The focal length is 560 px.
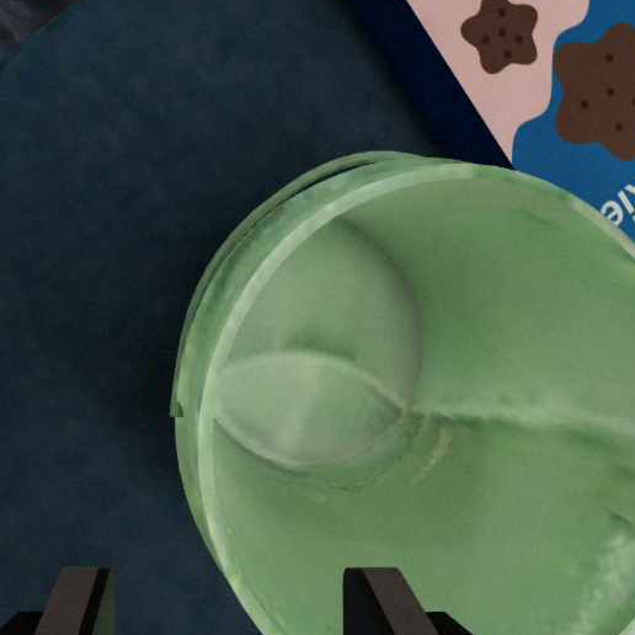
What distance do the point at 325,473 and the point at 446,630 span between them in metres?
0.194

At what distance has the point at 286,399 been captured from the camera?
0.888ft

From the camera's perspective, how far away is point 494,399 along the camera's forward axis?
10.03 inches

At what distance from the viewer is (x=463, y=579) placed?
0.723 ft

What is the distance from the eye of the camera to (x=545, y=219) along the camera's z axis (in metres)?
0.181

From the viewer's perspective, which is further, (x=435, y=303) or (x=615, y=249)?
(x=435, y=303)

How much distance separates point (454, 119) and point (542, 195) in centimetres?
10.5

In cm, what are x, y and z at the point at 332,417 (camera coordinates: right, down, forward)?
(0.4, 4.3, 28.0)

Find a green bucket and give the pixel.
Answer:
[558, 433]

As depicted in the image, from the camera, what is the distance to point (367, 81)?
0.260 meters

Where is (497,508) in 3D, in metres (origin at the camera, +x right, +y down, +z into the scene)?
(0.060, 0.063, 0.236)

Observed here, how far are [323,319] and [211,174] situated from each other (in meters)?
0.085

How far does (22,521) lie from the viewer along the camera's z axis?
24.1cm

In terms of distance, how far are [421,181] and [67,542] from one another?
0.703 feet

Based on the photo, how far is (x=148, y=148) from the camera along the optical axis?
0.229 meters

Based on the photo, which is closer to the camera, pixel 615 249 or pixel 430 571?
pixel 615 249

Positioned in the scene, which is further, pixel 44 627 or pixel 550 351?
pixel 550 351

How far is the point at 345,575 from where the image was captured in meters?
0.090
